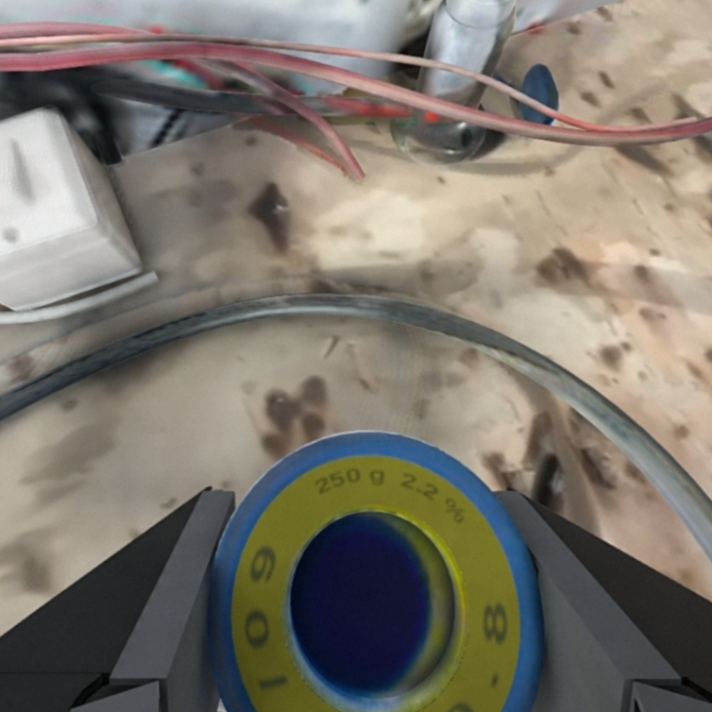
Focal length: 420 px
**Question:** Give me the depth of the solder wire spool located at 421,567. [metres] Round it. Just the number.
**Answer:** 0.07

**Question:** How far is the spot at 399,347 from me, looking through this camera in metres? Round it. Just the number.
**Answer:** 0.18

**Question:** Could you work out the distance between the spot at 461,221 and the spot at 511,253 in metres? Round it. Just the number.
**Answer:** 0.03

